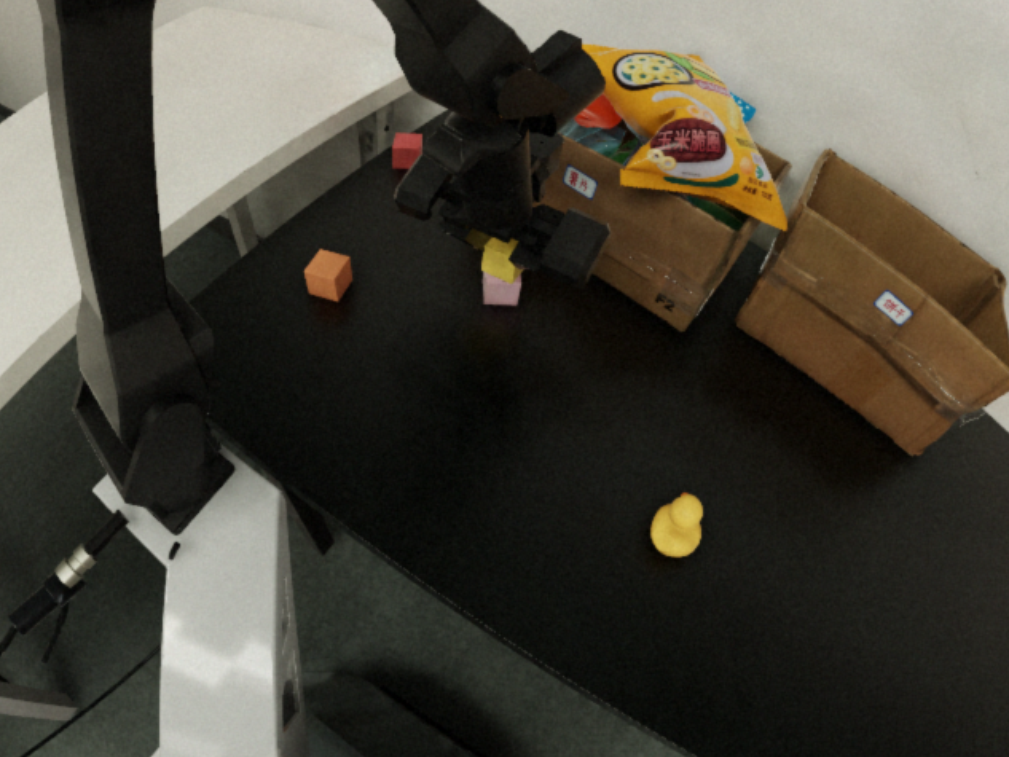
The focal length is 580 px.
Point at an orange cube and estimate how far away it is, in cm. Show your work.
Pixel: (332, 268)
Endpoints: (322, 297), (334, 253)
Size in pixels = sqrt((334 - 322)^2 + (297 - 253)^2) = 46 px
Actual size: about 4.7 cm
Distance = focal length * actual size / size in pixels = 580 * 4.7 / 46 = 59.3 cm
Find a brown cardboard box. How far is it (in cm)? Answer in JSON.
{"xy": [925, 306], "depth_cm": 39.6}
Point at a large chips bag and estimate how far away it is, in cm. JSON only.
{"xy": [708, 120], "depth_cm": 41.6}
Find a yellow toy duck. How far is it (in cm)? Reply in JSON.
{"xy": [681, 536], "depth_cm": 44.3}
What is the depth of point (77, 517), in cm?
114.6
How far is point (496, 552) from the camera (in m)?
0.459
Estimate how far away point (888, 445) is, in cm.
52.2
